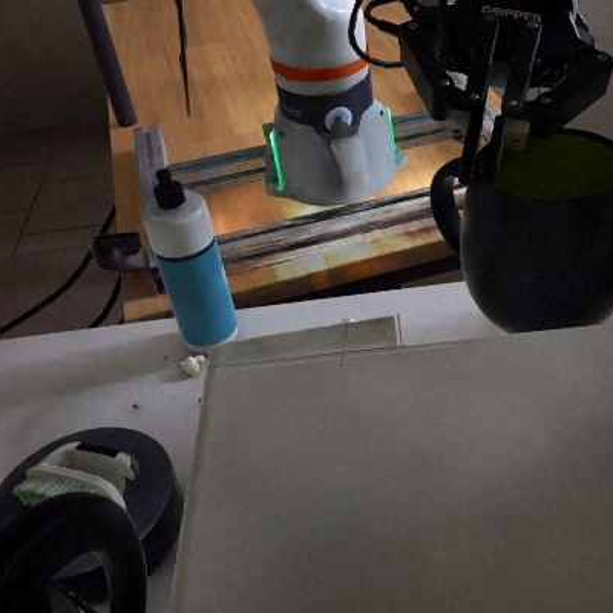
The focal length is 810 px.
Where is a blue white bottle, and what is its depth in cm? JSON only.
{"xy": [181, 275], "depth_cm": 79.7}
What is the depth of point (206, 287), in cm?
81.5
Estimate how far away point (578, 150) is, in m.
0.485
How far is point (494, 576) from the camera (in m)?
0.304
